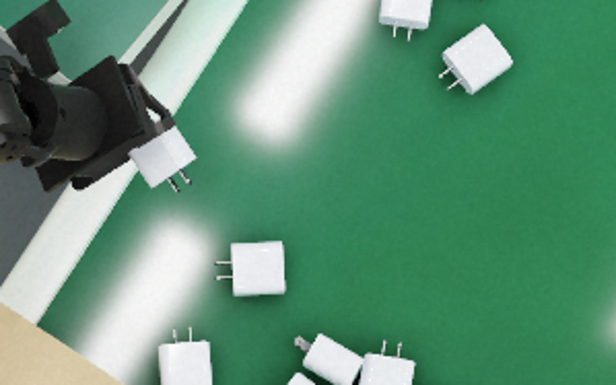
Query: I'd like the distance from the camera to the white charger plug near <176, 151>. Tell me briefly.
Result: 7.4 ft.
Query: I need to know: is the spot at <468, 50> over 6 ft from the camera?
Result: Yes.
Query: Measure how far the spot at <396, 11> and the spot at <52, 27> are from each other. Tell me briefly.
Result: Best guess: 1.1 ft.
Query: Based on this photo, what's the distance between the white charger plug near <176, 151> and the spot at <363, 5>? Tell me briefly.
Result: Estimated: 0.8 ft.
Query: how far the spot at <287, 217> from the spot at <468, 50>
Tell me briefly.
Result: Close to 0.7 ft.
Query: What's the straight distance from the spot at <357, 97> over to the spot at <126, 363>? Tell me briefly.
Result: Close to 1.0 ft.
